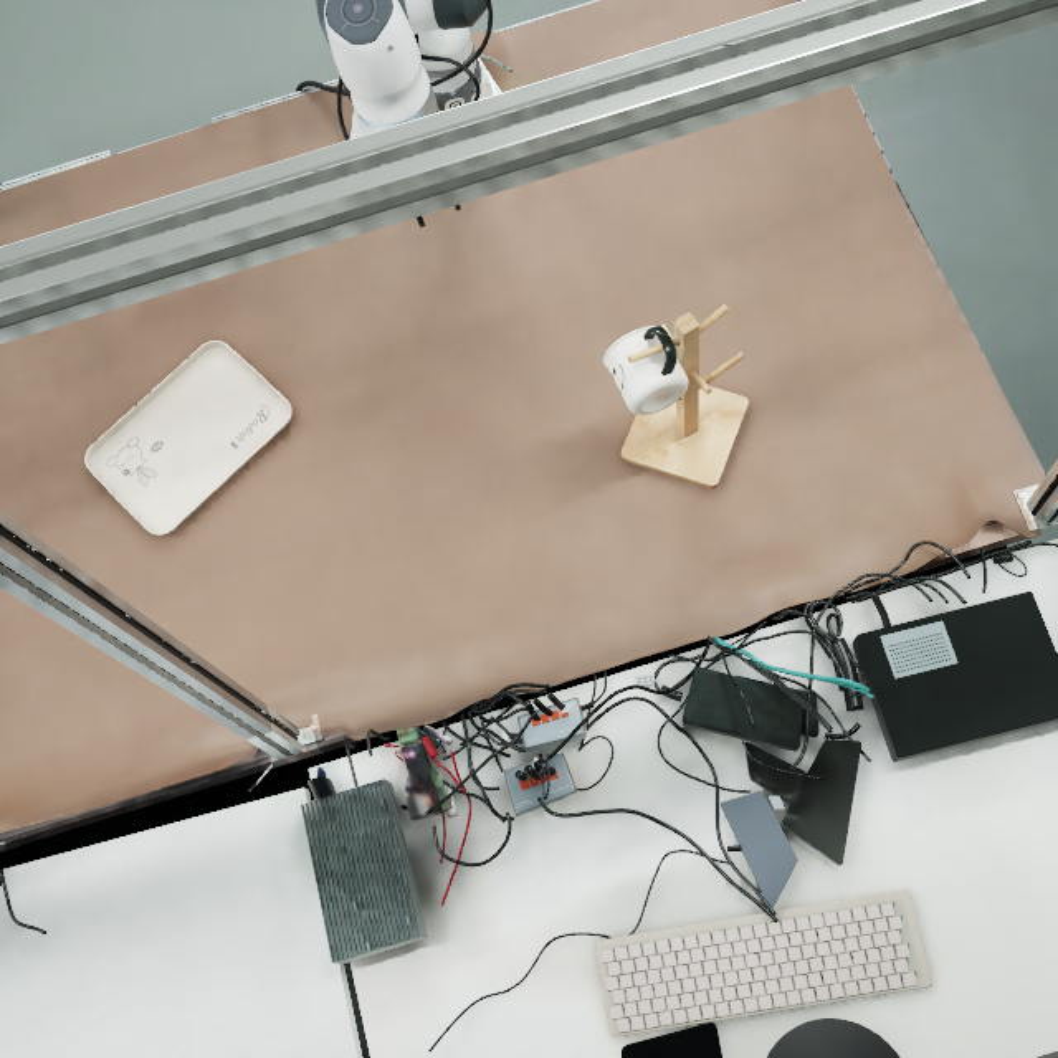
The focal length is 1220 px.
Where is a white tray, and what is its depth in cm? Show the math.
Position in the image: (164, 460)
Edge pixels: (118, 500), (256, 372)
Apparent size = √((256 − 118)² + (500 − 372)²) = 188 px
Actual size ≈ 30.8 cm
Distance = focal length × actual size ÷ apparent size = 1220 × 30.8 ÷ 188 = 199.9 cm
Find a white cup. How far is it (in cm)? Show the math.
Position in the image: (668, 379)
Edge pixels: (627, 333), (668, 406)
Apparent size = √((668 − 627)² + (406 − 333)²) = 84 px
Actual size ≈ 11.7 cm
Distance = focal length × actual size ÷ apparent size = 1220 × 11.7 ÷ 84 = 169.9 cm
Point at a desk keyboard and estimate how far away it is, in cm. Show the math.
Position in the image: (680, 964)
Edge pixels: (603, 988), (922, 937)
Apparent size = √((922 − 603)² + (988 − 937)²) = 323 px
Actual size ≈ 42.9 cm
Distance = focal length × actual size ÷ apparent size = 1220 × 42.9 ÷ 323 = 162.0 cm
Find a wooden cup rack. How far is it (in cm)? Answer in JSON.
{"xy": [671, 443], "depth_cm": 188.7}
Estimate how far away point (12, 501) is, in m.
2.008
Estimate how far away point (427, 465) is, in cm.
194.0
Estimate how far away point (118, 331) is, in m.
2.100
